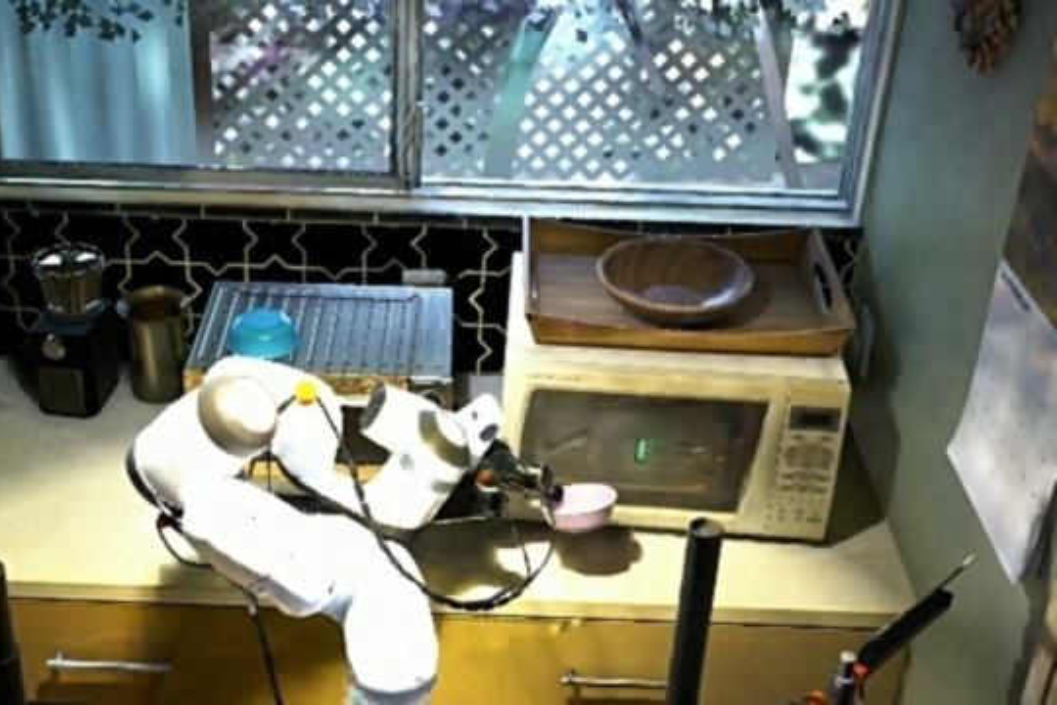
Judging from the image, the coffee grinder is about 0.31m long.
The physical width of the coffee grinder comes out to 0.16m.
The camera sees the coffee grinder at a depth of 2.56m.
The camera depth at the pink bowl at column 580, row 508 is 2.25m.
